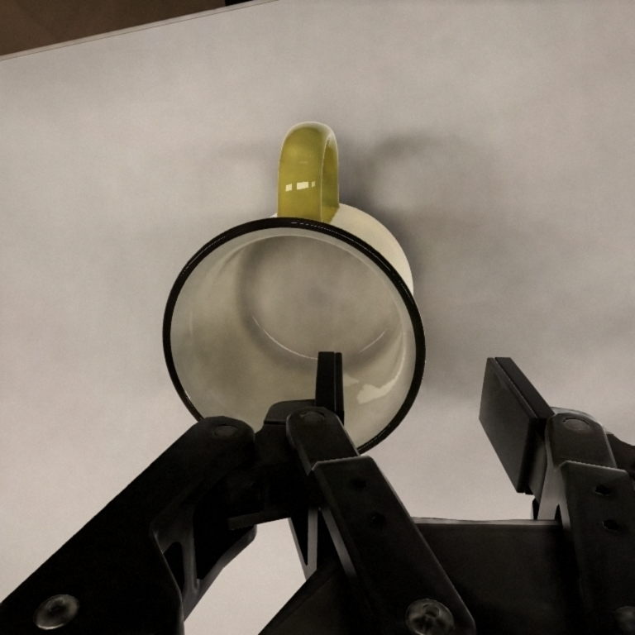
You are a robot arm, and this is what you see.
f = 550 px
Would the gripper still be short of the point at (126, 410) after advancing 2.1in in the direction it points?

Yes

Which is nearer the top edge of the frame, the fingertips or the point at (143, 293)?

The point at (143, 293)

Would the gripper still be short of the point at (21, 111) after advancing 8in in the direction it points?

No

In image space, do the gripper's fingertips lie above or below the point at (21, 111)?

Below

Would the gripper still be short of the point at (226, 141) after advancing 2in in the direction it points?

Yes

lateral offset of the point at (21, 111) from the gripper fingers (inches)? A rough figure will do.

7in left

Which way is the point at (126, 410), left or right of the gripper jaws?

Left

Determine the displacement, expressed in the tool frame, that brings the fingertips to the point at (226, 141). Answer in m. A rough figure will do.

0.08m left, then 0.07m up, then 0.12m forward

